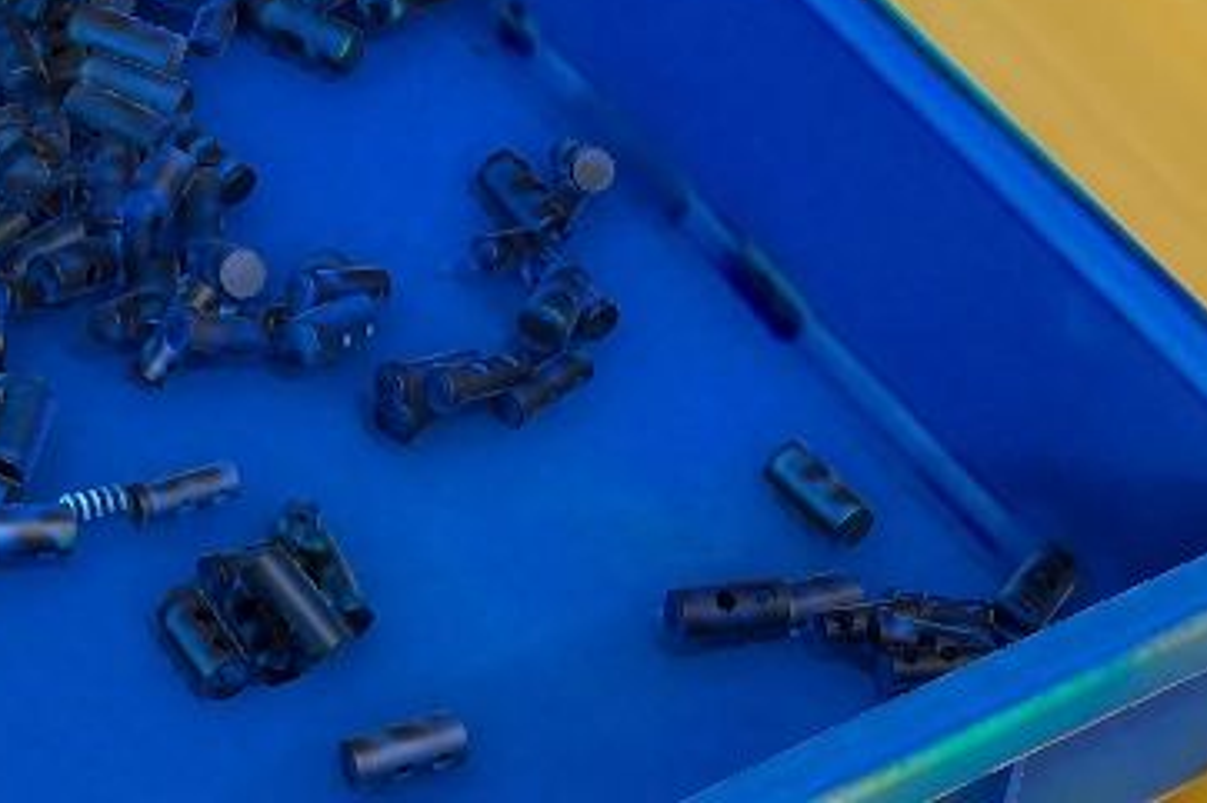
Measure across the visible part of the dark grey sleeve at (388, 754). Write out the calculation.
True size ≈ 2.0 cm
Edges: (340, 768), (466, 732)
Size in the image = √((466 − 340)² + (768 − 732)²) = 131 px
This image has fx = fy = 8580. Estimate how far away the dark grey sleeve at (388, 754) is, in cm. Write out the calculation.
Depth = focal length × true size / size in the image = 8580 × 2.0 / 131 = 131.0 cm
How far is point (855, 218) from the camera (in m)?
1.37
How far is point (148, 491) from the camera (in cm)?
133.7
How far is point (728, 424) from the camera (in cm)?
137.1
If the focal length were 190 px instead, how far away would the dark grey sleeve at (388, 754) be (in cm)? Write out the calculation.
Depth = focal length × true size / size in the image = 190 × 2.0 / 131 = 2.9 cm
